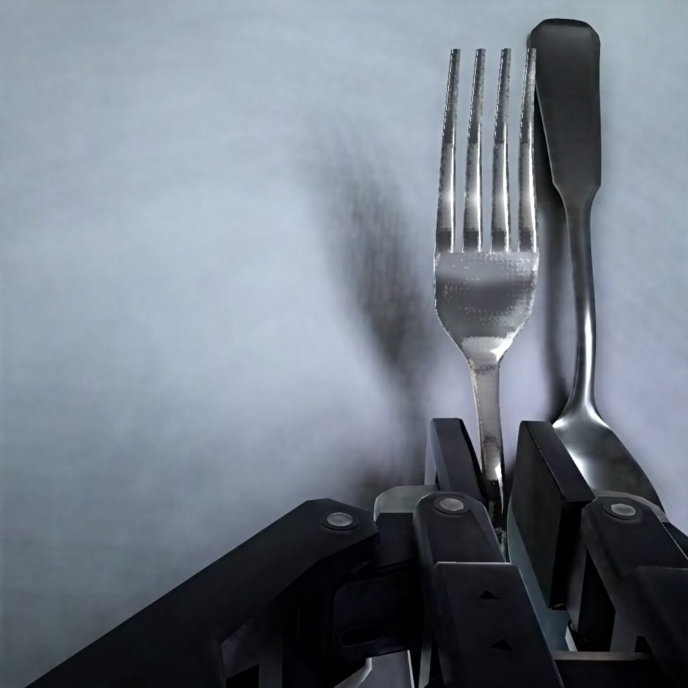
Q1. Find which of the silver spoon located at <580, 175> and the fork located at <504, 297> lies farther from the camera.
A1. silver spoon

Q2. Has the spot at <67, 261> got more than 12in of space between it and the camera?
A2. no

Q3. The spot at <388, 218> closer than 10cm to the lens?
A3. no

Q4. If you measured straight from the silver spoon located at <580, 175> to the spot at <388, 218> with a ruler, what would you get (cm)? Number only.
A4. 5.3

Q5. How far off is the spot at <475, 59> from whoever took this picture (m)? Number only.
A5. 0.164

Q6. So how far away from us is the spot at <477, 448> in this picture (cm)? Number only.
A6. 20.2

